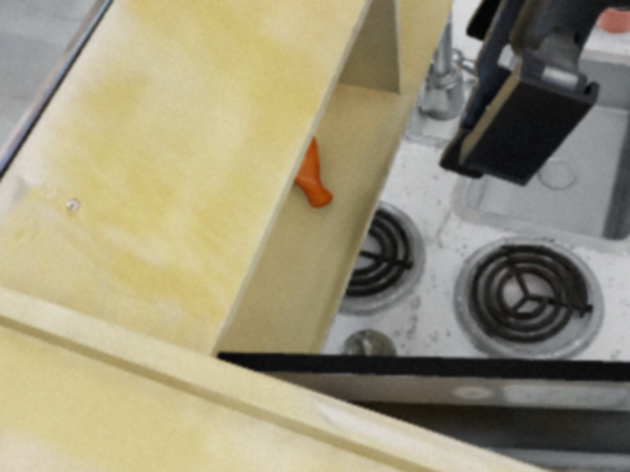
Question: Depth estimate for the surface at 588,129, please. No need to be exact. Tell me briefly.
Answer: It's roughly 38 inches from the lens.

Question: Depth estimate for the surface at 136,30, please. No need to be exact. Tell me briefly.
Answer: It's roughly 18 inches from the lens.

Question: Depth estimate for the surface at 255,119, please. No need to be exact. Tell me briefly.
Answer: It's roughly 16 inches from the lens.

Question: Depth estimate for the surface at 266,19, please. No need to be exact. Tell me briefly.
Answer: It's roughly 17 inches from the lens.

Question: Depth estimate for the surface at 627,372, please. No need to be exact. Tell me briefly.
Answer: It's roughly 13 inches from the lens.

Question: Depth estimate for the surface at 218,459, please. No need to be exact. Tell me briefly.
Answer: It's roughly 12 inches from the lens.

